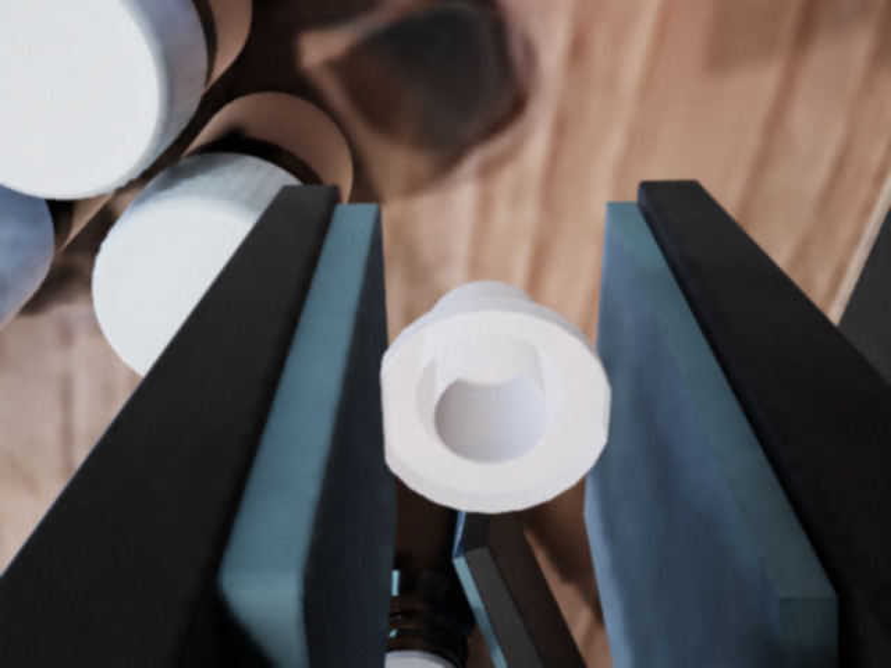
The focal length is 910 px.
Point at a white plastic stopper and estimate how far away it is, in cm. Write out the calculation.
Location: (469, 427)
Opposite edges: (490, 281), (502, 511)
Span in pixels = √((502 − 490)² + (511 − 281)²) = 230 px
Actual span ≈ 1.8 cm
Distance = focal length × actual span / span in pixels = 910 × 1.8 / 230 = 7.1 cm
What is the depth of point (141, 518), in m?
0.032
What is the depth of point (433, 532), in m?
0.160
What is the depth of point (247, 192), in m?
0.102
